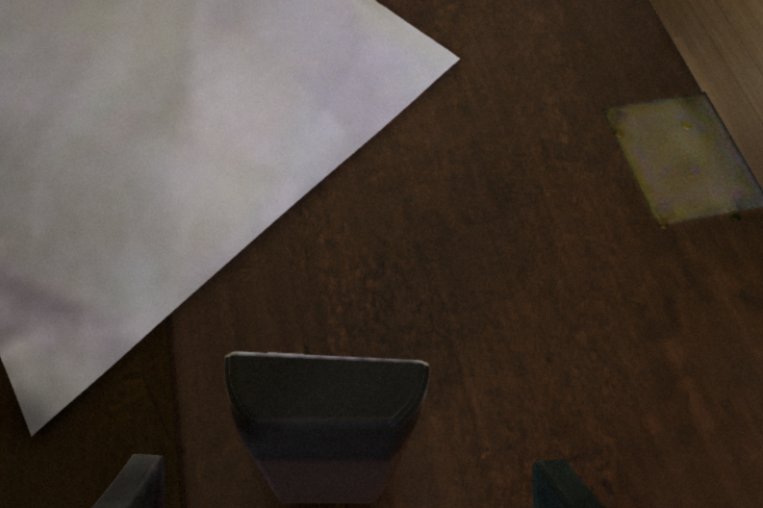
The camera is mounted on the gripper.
Estimate the distance between the fingertips and the white paper sheet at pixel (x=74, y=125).
1: 14.2cm 2: 3.0cm 3: 31.0cm 4: 6.5cm
Answer:
3
I want to know the distance between the gripper fingertips and the spot at pixel (x=497, y=55).
1: 8.3cm 2: 16.5cm 3: 33.0cm
Answer:
3
So is the spot at pixel (x=129, y=379) left of the fingers, or right of them?
1: left 2: right
Answer:
1
Guess how far the spot at pixel (x=129, y=379) is from the lens.
1: 35.3cm 2: 19.8cm 3: 63.0cm
Answer:
1
